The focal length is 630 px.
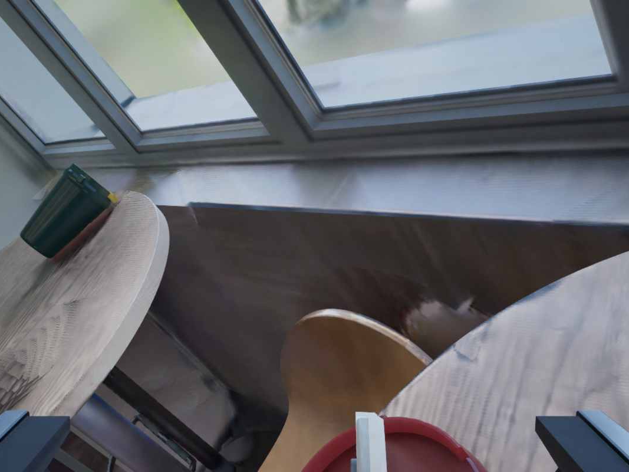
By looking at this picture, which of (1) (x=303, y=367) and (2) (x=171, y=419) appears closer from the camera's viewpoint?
(1) (x=303, y=367)

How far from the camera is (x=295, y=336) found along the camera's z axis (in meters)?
0.806

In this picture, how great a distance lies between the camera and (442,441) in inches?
9.62

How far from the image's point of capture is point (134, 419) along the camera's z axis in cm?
176.7

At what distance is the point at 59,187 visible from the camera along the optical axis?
95.8cm

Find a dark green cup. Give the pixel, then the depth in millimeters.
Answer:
[71, 205], 952 millimeters

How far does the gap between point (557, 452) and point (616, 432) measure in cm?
1.0

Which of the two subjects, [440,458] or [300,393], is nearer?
[440,458]

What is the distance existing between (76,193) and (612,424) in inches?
37.19

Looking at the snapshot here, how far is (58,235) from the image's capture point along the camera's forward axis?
955 mm

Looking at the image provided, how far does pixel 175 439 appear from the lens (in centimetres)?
165.9

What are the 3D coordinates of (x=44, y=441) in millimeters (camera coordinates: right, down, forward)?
(-43, 33, 101)

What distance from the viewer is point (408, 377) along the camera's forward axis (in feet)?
2.261

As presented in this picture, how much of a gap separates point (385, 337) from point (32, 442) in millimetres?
597

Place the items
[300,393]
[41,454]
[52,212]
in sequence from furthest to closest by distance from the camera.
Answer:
[52,212] → [300,393] → [41,454]

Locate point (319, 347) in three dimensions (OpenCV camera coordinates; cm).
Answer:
(0.6, 13.8, 78.7)

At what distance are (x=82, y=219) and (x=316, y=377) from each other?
44.0cm

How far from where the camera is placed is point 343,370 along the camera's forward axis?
776 mm
